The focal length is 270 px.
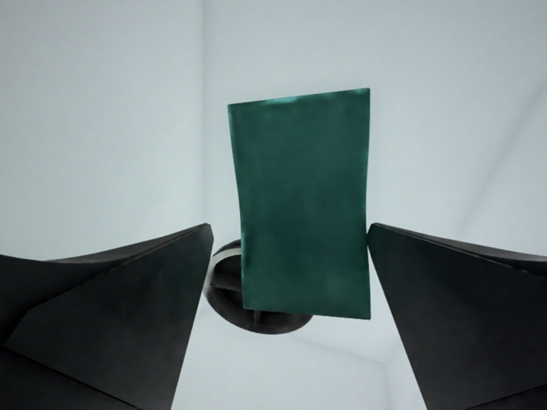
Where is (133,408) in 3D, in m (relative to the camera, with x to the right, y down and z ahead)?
(-0.033, 0.048, 0.064)

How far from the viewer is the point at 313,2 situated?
12.5 cm

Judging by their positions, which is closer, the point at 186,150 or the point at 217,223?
the point at 186,150

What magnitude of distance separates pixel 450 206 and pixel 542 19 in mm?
88

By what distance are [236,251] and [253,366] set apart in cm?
10.0

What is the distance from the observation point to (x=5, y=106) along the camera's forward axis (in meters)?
0.064

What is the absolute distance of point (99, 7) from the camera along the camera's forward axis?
0.269 ft

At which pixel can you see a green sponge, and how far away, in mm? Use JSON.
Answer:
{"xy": [319, 218], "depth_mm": 132}

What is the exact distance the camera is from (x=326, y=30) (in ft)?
0.422

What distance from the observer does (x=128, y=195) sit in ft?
0.374

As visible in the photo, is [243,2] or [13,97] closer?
[13,97]

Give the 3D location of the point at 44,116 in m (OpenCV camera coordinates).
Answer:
(-0.063, -0.024, 0.074)

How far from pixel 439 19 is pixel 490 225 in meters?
0.099

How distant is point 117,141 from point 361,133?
101 millimetres

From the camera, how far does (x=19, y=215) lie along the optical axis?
7.3 cm

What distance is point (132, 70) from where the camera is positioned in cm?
10.1

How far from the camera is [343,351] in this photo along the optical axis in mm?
226

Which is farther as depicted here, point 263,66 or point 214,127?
point 214,127
